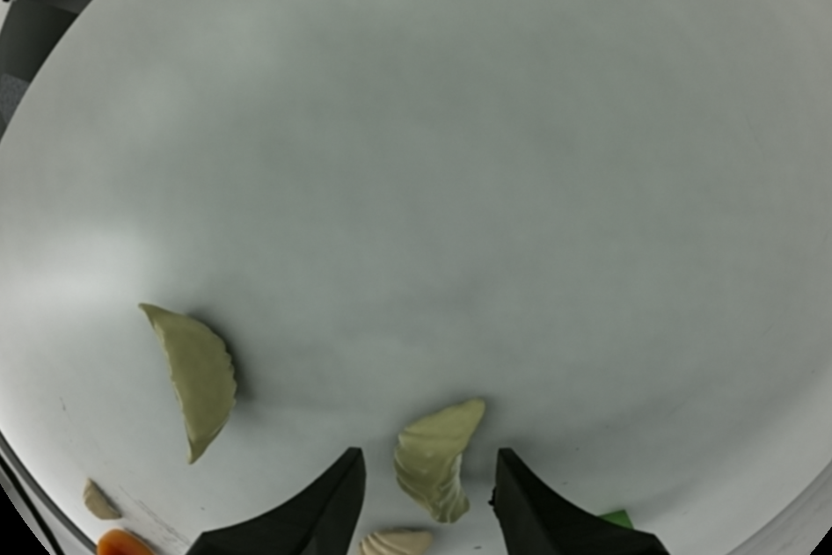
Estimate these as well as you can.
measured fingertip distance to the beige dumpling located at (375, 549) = 0.078 m
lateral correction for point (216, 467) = left 0.110 m
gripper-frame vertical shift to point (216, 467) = down 0.035 m
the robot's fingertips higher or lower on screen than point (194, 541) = higher
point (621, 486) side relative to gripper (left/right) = right
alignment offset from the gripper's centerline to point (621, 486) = right 0.102 m, then down 0.049 m
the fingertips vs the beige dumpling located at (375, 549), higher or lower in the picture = higher
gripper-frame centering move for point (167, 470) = left 0.158 m, then down 0.058 m
